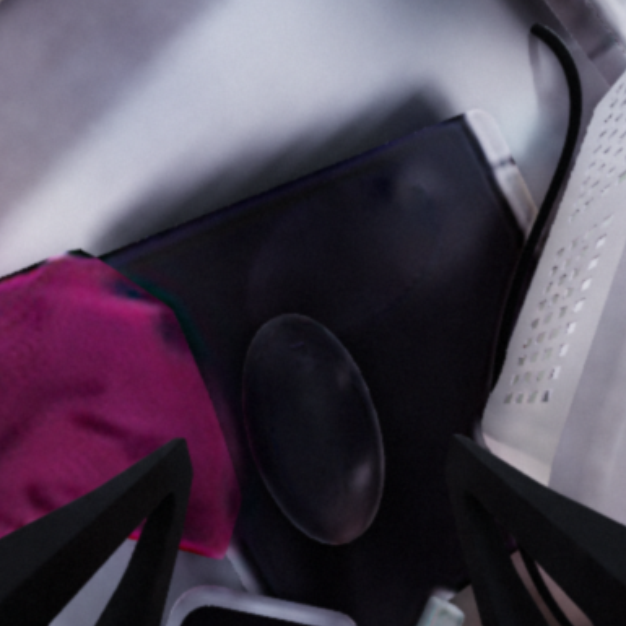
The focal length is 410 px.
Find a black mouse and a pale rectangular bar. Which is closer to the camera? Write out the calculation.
Black mouse: at (342, 472), depth ≈ 16.7 cm
Pale rectangular bar: at (438, 612), depth ≈ 20.1 cm
Comparison: 16.7 < 20.1
Closer: black mouse
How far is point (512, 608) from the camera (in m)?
0.089
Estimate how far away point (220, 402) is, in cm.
19.1
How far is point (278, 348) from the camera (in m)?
0.172
